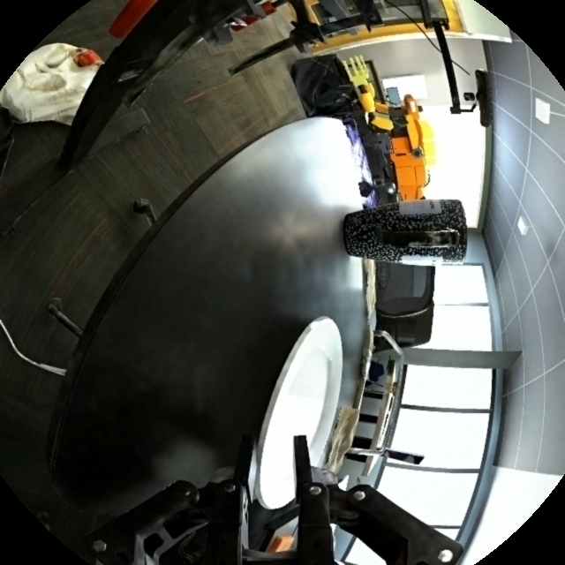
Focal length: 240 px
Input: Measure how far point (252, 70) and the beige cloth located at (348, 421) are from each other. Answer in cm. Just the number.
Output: 187.8
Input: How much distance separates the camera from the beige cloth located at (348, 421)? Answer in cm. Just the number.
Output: 34.2
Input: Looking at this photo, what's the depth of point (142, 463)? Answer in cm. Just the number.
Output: 7.0
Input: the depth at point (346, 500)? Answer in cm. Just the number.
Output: 6.4
